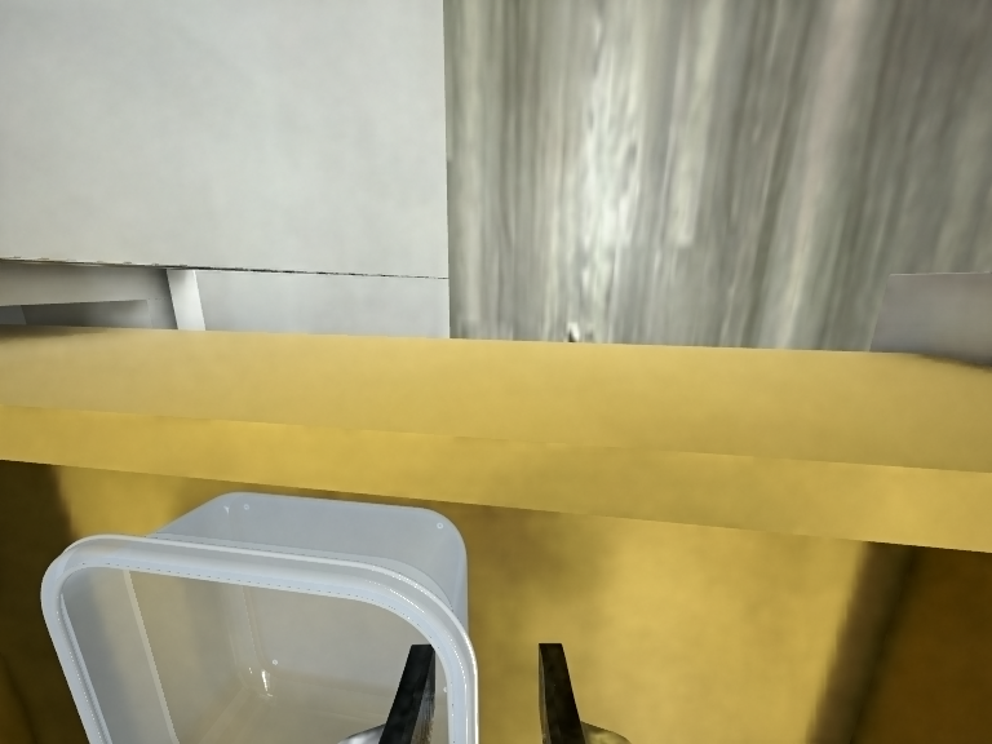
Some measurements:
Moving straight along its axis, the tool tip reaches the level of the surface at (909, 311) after 3.2 centimetres.
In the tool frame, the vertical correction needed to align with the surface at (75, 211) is 16.6 centimetres up.
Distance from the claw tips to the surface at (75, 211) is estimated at 24.6 centimetres.
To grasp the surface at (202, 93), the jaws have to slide left.
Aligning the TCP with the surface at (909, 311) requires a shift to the right.
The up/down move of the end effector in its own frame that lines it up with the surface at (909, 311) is 12.1 centimetres up.
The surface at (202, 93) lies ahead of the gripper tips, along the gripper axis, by 8.4 centimetres.
